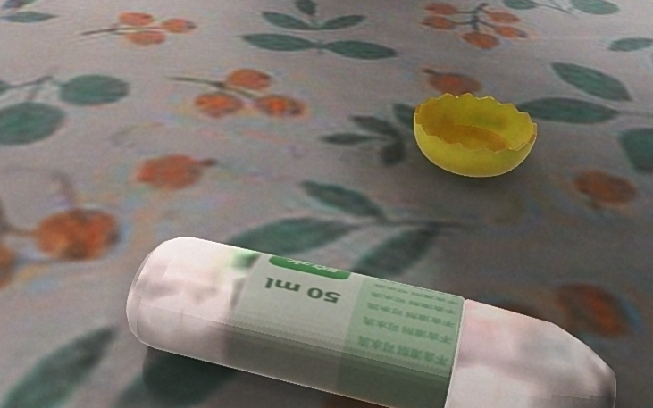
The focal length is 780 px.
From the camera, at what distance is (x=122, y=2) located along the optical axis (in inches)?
17.45

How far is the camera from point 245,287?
0.199 meters

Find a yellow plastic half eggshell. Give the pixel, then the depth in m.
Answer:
[490, 134], 0.328 m

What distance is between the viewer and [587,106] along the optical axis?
14.72 inches

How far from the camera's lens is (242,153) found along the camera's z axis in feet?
1.024

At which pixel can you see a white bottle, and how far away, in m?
[375,356], 0.189 m

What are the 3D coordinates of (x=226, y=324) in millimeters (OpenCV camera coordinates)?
(-25, 30, 195)

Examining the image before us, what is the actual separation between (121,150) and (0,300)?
9.4 centimetres

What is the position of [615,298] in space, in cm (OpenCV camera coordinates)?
(9.2, 3.0, 25.4)

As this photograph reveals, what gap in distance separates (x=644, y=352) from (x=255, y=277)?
0.119m

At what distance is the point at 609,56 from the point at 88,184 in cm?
28.9

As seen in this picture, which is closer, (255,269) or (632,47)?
(255,269)

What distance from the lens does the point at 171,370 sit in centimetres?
21.1

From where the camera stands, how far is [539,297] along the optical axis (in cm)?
25.1

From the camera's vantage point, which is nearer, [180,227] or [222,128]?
[180,227]

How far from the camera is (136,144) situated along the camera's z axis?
1.021ft

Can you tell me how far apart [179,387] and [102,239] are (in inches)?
2.84

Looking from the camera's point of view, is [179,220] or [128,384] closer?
[128,384]

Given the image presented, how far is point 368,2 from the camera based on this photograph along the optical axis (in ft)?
1.555
